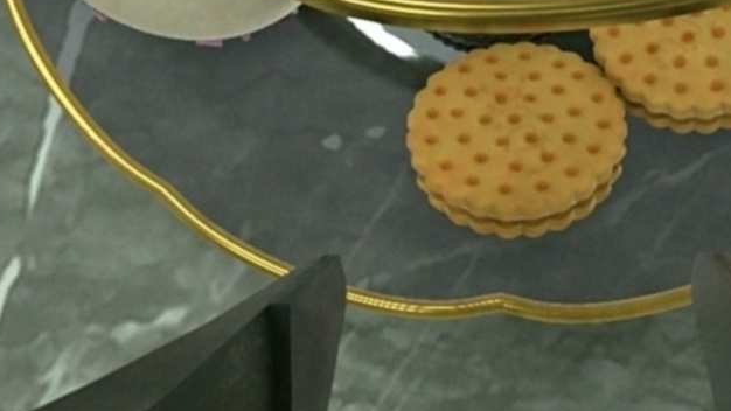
nearest to the jaws — the orange cookie at (502, 136) or the surface at (133, 217)?
=> The orange cookie at (502, 136).
Should the end effector go left or right so it's aligned with the surface at (464, 364)?
=> Left.
